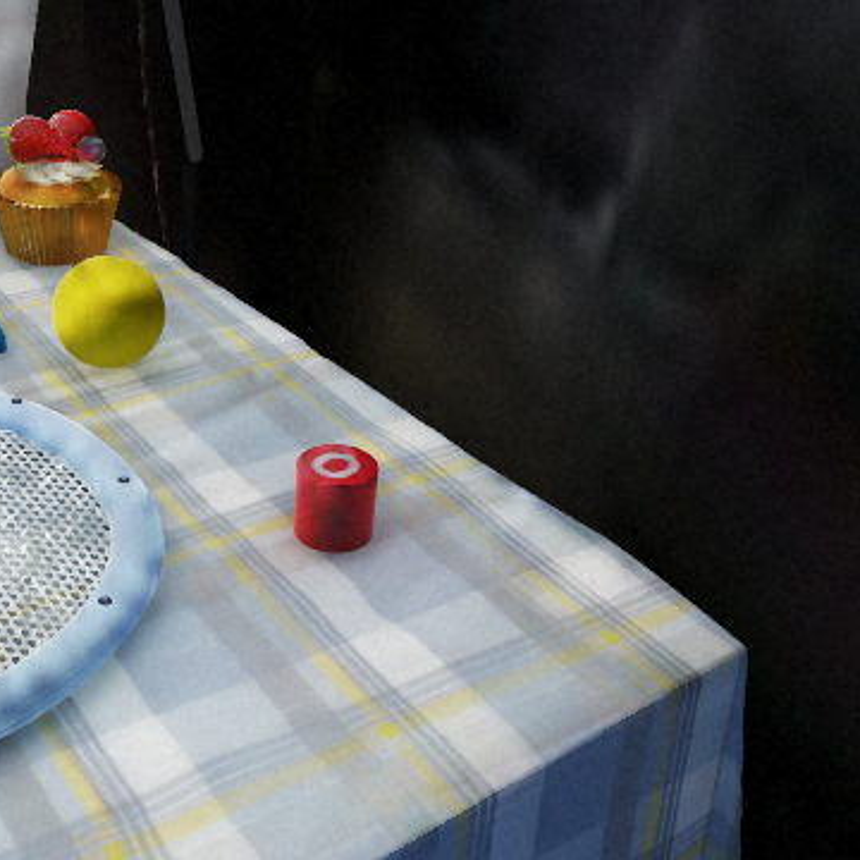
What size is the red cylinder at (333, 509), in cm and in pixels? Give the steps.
Physical span ≈ 4.0 cm
Edge pixels: (330, 554), (339, 444)
Span in pixels = √((339 − 330)² + (554 − 444)²) = 110 px
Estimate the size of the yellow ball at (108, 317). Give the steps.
Physical span ≈ 4.8 cm
Edge pixels: (108, 256), (108, 367)
Span in pixels = 367 − 256 = 111 px
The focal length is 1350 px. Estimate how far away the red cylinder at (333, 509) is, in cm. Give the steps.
Distance = focal length × physical span / span in pixels = 1350 × 4.0 / 110 = 49.1 cm
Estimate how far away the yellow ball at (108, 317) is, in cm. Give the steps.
Distance = focal length × physical span / span in pixels = 1350 × 4.8 / 111 = 58.4 cm
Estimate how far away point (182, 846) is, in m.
0.362
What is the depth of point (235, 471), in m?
0.529
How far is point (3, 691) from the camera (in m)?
0.389
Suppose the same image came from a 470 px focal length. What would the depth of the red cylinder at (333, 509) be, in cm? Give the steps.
Distance = focal length × physical span / span in pixels = 470 × 4.0 / 110 = 17.1 cm
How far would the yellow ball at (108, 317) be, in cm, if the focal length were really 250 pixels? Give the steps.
Distance = focal length × physical span / span in pixels = 250 × 4.8 / 111 = 10.8 cm
